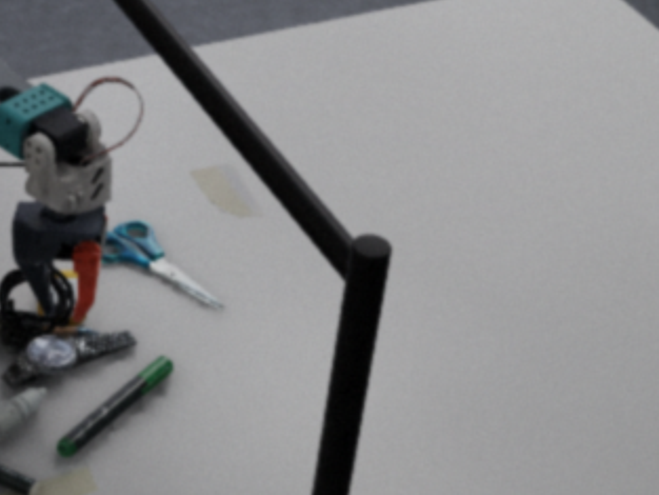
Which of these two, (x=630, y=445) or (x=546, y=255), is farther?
(x=546, y=255)

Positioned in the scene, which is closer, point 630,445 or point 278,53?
point 630,445

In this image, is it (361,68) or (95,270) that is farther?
(361,68)

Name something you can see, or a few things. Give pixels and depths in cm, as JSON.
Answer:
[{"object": "blue scissors", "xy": [133, 249], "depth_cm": 150.6}, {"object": "marker", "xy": [110, 409], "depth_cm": 134.1}, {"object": "black coiled cord", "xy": [64, 295], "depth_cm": 134.4}, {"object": "silver wristwatch", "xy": [49, 352], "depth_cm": 138.1}]

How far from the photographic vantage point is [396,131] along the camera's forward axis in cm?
170.8

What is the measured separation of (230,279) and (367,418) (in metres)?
0.195

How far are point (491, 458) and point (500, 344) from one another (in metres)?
0.137

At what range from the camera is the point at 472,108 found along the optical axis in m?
1.756

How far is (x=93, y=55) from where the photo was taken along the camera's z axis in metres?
3.121

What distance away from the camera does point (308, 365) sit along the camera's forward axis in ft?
4.689

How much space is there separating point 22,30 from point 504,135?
5.361 ft

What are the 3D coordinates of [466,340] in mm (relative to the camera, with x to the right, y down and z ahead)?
(115, 78, 1477)

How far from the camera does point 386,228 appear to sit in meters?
1.585

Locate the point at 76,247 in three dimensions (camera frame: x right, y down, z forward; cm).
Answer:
(-18.4, 0.0, 127.4)

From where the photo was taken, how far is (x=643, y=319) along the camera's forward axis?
5.006ft

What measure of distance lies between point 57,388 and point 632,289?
52.1cm

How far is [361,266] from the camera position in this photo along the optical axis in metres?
0.586

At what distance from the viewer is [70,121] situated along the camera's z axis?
1.241 meters
